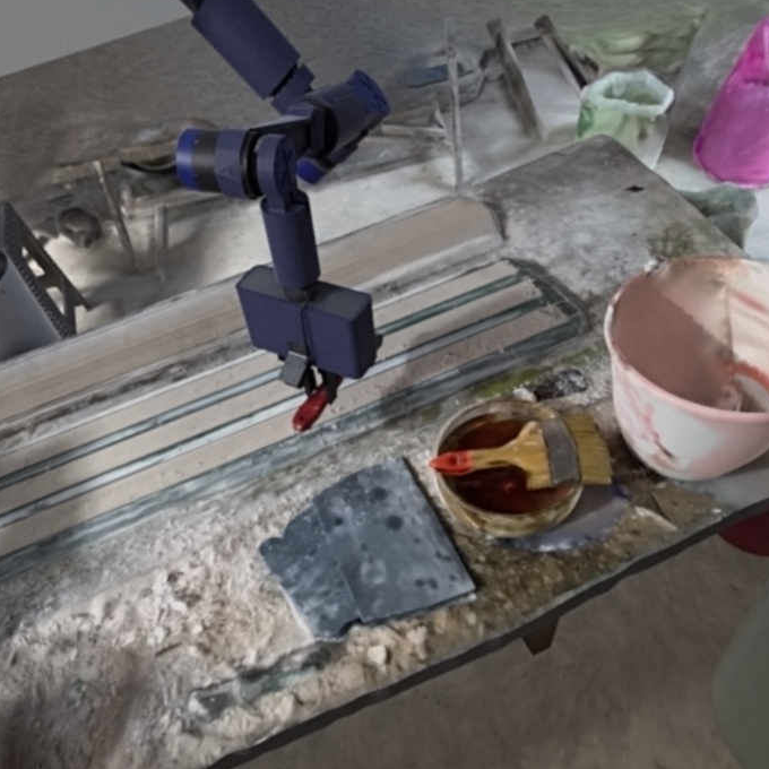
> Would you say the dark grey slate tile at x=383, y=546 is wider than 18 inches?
No.
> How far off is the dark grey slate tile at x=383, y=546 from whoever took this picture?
30.8 inches from the camera.
